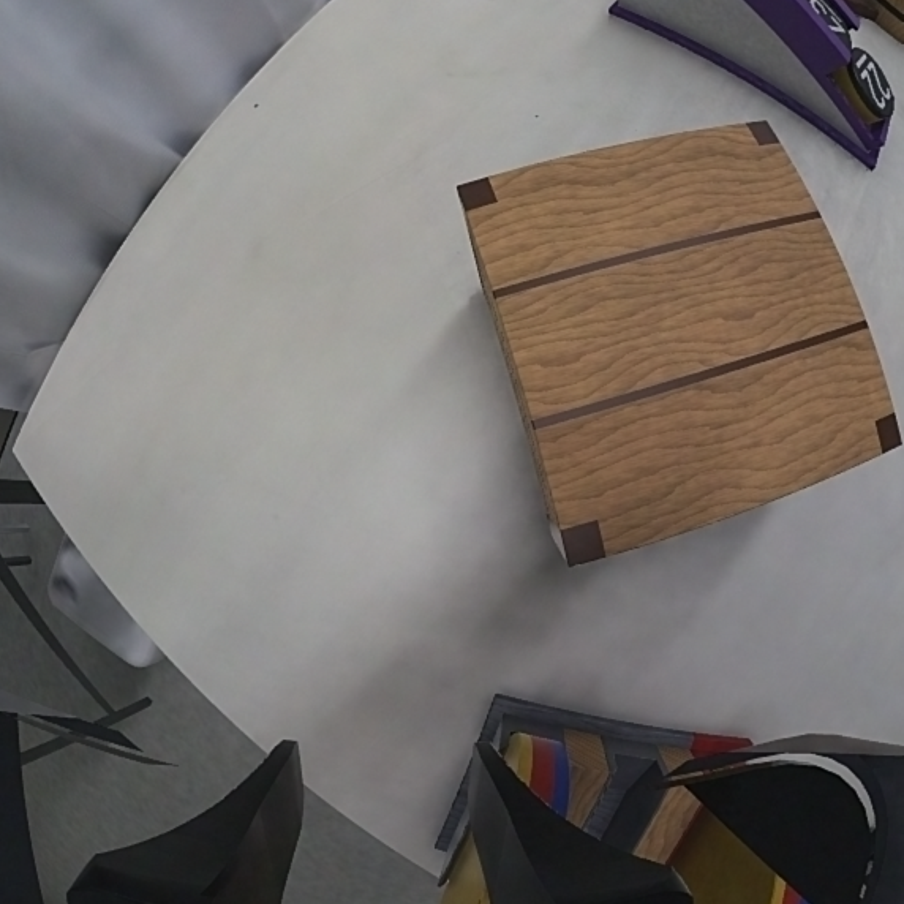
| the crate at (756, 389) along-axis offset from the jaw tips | 27 mm |
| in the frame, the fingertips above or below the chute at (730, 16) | below |
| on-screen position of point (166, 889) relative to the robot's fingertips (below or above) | below |
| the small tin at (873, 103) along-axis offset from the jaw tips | 62 mm |
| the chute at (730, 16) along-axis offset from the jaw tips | 89 mm |
